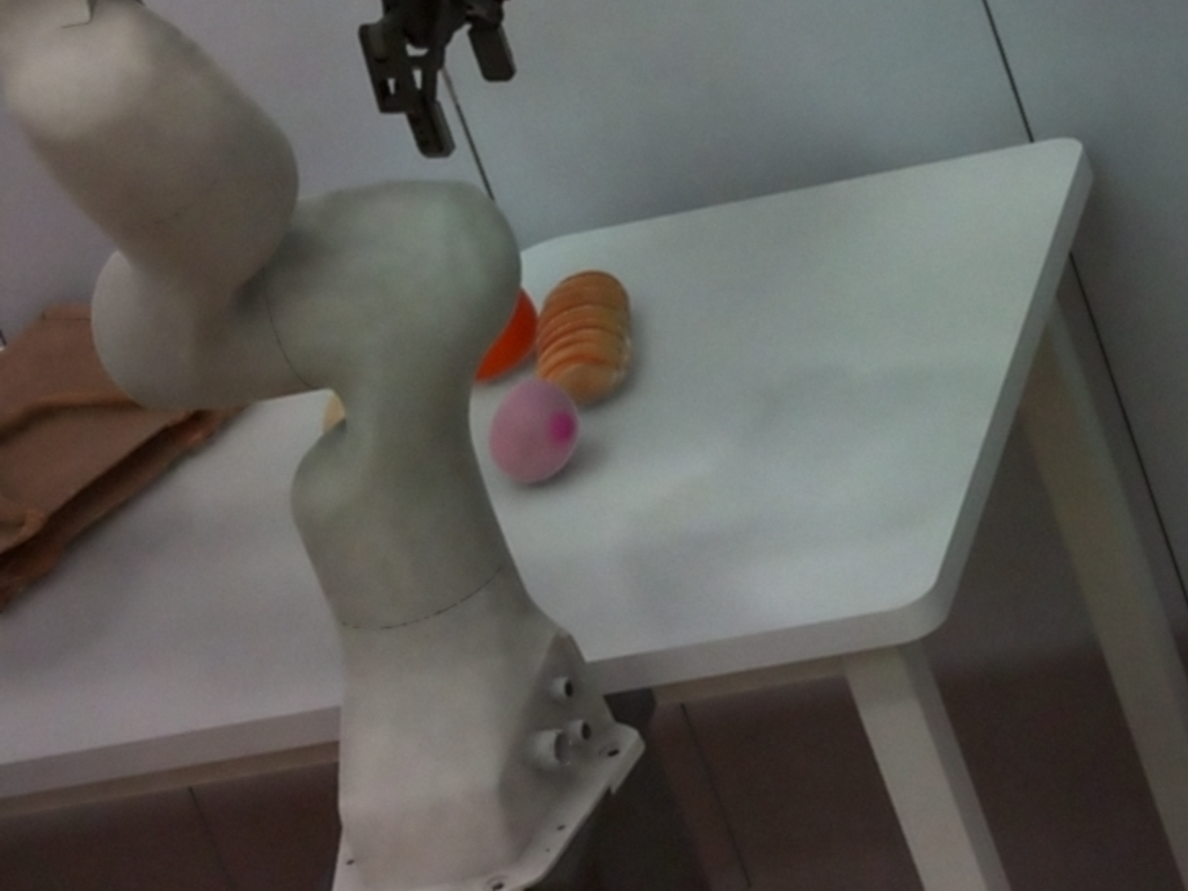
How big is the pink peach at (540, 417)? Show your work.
Physical span ≈ 6.7 cm
Opposite edges: (511, 477), (557, 385)
Span in the image = sqrt((557 - 511)^2 + (477 - 385)^2) = 103 px
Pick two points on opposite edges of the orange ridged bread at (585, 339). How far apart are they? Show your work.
Physical span ≈ 6.6 cm
Opposite edges: (536, 337), (633, 341)
Span in the image = sqrt((633 - 536)^2 + (341 - 337)^2) = 97 px
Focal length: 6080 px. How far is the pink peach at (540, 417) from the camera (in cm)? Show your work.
Distance = focal length * physical span / span in the image = 6080 * 6.7 / 103 = 395.5 cm
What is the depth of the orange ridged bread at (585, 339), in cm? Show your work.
Distance = focal length * physical span / span in the image = 6080 * 6.6 / 97 = 413.7 cm
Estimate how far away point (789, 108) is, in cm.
419.0
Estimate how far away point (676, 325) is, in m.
4.09
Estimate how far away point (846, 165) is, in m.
4.20
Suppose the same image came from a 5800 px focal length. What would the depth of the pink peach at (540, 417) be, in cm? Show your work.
Distance = focal length * physical span / span in the image = 5800 * 6.7 / 103 = 377.3 cm
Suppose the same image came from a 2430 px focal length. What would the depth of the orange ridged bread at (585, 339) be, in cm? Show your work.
Distance = focal length * physical span / span in the image = 2430 * 6.6 / 97 = 165.3 cm
